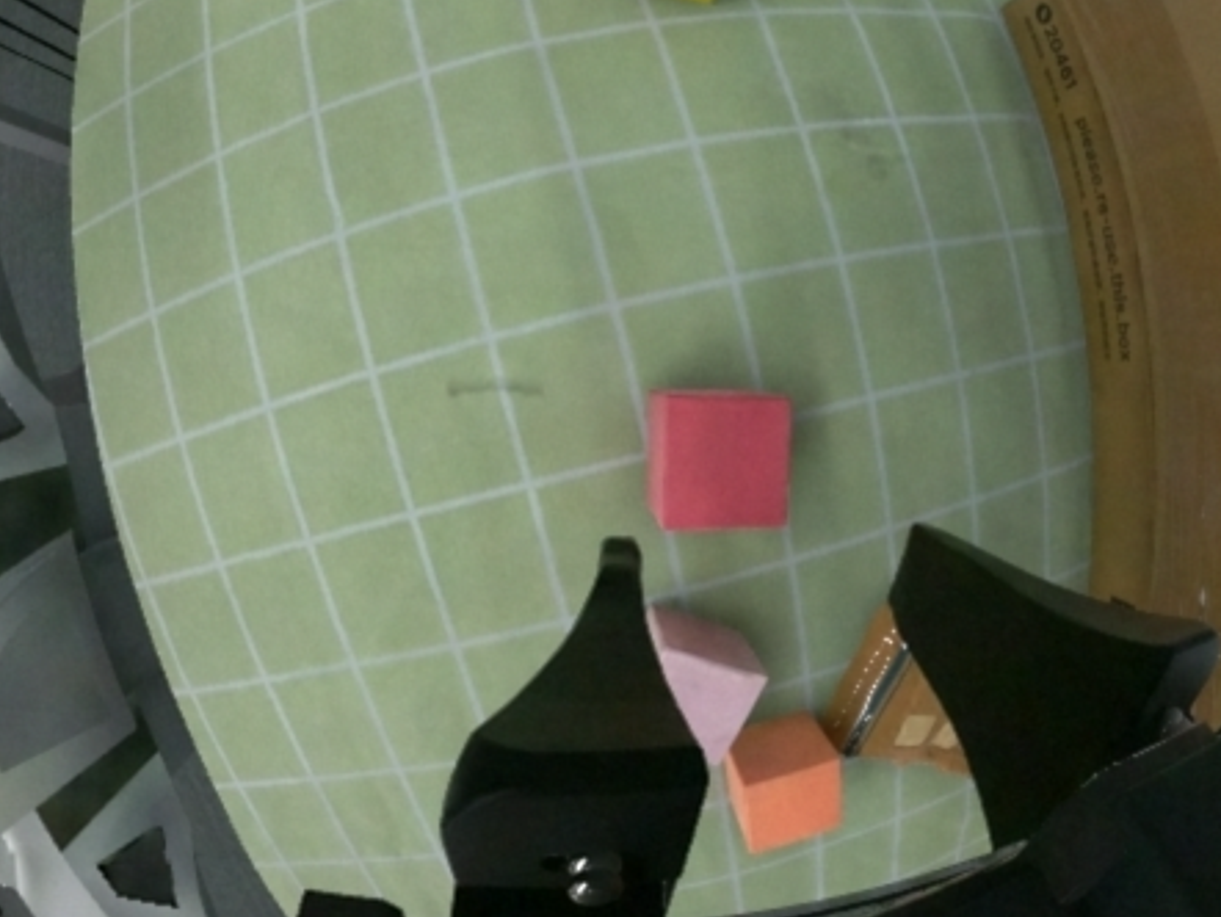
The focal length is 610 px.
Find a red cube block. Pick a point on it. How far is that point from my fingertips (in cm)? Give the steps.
Where the fingertips would meet: pixel (773, 568), depth ≈ 12.1 cm
Red cube block: pixel (727, 470), depth ≈ 15.7 cm
Forward = object depth - fingertip depth = 15.7 - 12.1 = 3.6 cm
Right of the fingertips ≈ 0.0 cm
Down from the fingertips ≈ -2.0 cm
Distance = √(forward² + right² + down²) = √(3.6² + 0.0² + (-2.0)²) = 4.1 cm
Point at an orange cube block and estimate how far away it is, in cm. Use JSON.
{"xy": [783, 771], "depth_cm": 17.5}
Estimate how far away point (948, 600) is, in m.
0.100
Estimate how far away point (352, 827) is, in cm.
21.7
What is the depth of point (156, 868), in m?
0.303
